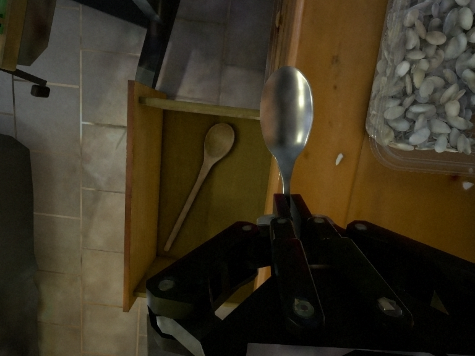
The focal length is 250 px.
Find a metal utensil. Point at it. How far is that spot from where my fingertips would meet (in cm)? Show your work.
Where the fingertips would meet: pixel (285, 206), depth ~ 17.3 cm
Metal utensil: pixel (287, 109), depth ~ 16.3 cm
Ahead = object depth - fingertip depth = 16.3 - 17.3 = -1.0 cm
Right of the fingertips ~ 0.0 cm
Down from the fingertips ~ -6.4 cm
Distance = sqrt(ahead**2 + right**2 + down**2) = sqrt((-1.0)**2 + 0.0**2 + (-6.4)**2) = 6.5 cm
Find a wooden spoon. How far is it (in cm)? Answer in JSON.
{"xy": [221, 137], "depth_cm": 50.5}
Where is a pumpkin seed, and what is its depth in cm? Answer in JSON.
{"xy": [417, 79], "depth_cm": 21.6}
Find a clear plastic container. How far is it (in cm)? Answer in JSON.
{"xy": [396, 29], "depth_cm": 17.6}
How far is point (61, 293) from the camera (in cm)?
131.9
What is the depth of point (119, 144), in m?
1.16
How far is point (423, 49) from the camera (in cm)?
21.6
